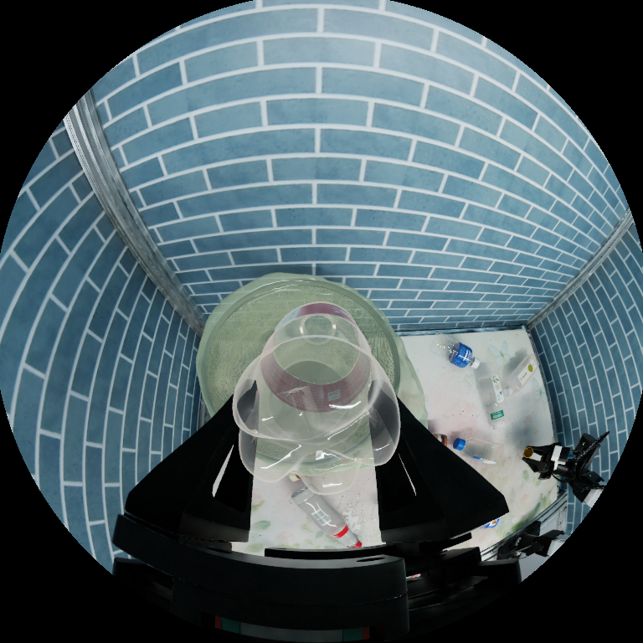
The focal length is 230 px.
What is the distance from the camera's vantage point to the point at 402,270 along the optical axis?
1.412ft

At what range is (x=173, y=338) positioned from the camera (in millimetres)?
443

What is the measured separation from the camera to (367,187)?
27.7cm

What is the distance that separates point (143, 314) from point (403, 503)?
0.47 metres

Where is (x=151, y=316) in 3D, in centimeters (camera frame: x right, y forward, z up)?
(-33.8, 36.3, 1.1)

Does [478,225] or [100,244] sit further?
[478,225]

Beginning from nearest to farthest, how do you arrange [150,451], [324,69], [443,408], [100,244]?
1. [324,69]
2. [100,244]
3. [150,451]
4. [443,408]

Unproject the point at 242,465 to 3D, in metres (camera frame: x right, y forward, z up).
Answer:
(-0.034, 0.080, -0.062)

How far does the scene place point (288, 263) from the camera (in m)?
0.41

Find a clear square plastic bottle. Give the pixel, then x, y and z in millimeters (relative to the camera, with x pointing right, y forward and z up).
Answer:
(520, 374), at (610, 492, -163)

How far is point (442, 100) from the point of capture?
14.9 cm

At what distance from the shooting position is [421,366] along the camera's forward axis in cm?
57.1

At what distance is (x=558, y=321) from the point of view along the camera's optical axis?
0.51 meters

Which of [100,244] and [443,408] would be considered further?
[443,408]

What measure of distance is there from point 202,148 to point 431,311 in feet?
2.04

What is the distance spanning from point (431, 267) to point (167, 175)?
500 mm

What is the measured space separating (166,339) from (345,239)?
42.0cm

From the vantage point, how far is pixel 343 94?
0.528ft
